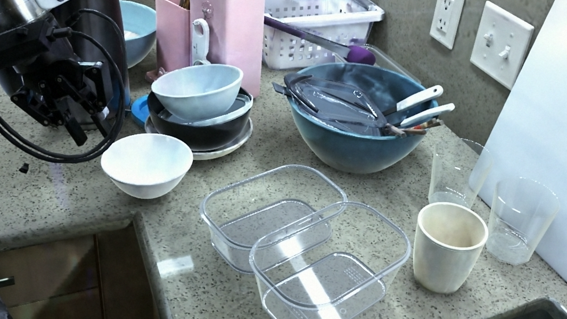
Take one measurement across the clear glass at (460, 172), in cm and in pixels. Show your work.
Actual size ≈ 8.2 cm
Edge pixels: (431, 169), (486, 176)
Size in the image = √((486 - 431)² + (176 - 169)²) = 55 px
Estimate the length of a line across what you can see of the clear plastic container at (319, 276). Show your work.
Actual size ≈ 19.9 cm
Edge pixels: (260, 299), (403, 232)
Size in the image = √((403 - 260)² + (299 - 232)²) = 158 px
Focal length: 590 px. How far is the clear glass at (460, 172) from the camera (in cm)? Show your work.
Depth = focal length · actual size / size in the image = 590 · 8.2 / 55 = 88.0 cm
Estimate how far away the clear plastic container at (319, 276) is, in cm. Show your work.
Depth = focal length · actual size / size in the image = 590 · 19.9 / 158 = 74.3 cm
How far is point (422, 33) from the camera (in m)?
1.197
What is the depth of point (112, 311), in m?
0.968
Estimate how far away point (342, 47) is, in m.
1.243
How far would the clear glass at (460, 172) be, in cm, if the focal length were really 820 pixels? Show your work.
Depth = focal length · actual size / size in the image = 820 · 8.2 / 55 = 122.3 cm
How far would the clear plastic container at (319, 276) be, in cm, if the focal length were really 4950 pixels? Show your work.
Depth = focal length · actual size / size in the image = 4950 · 19.9 / 158 = 623.4 cm
